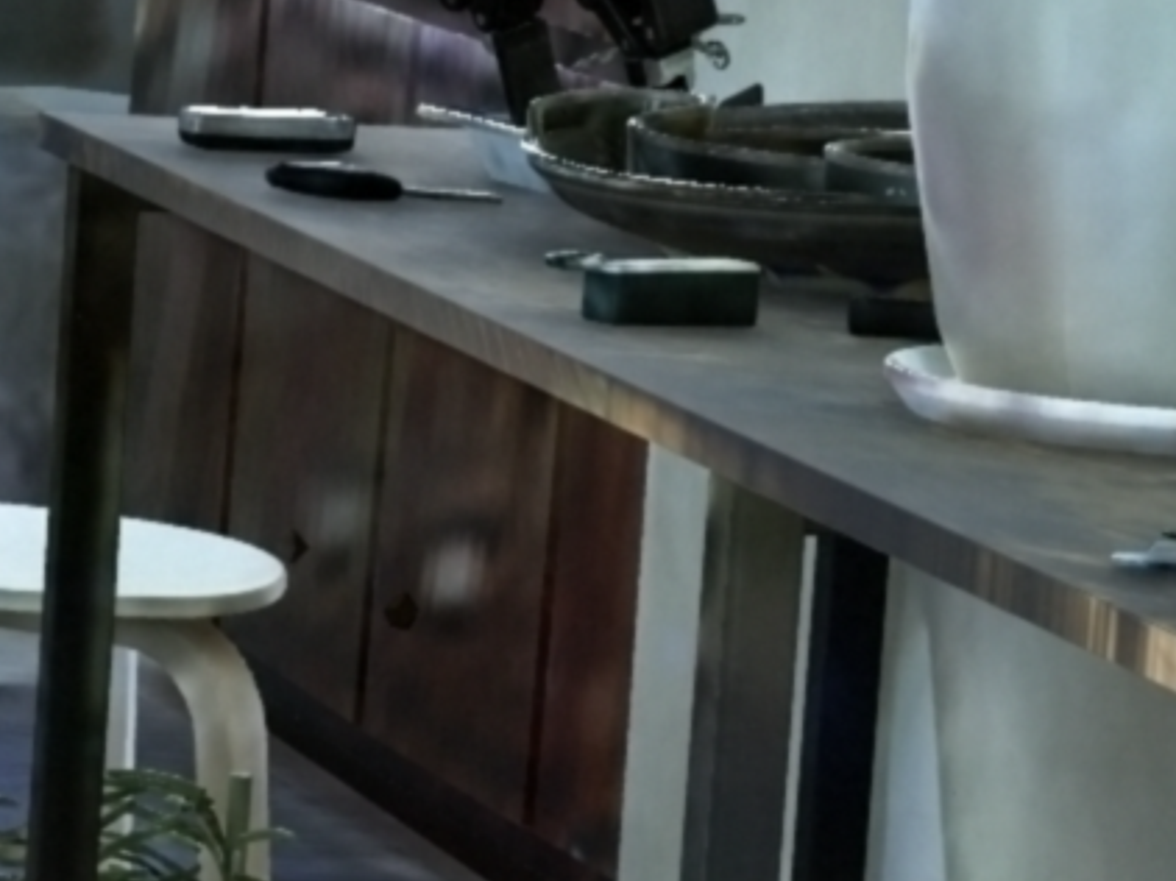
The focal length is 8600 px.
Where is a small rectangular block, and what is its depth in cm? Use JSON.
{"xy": [645, 282], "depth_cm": 282.1}
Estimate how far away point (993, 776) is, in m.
3.44
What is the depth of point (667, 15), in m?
3.16
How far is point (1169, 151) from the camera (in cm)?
255.4
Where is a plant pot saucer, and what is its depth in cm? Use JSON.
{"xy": [946, 405], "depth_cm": 260.1}
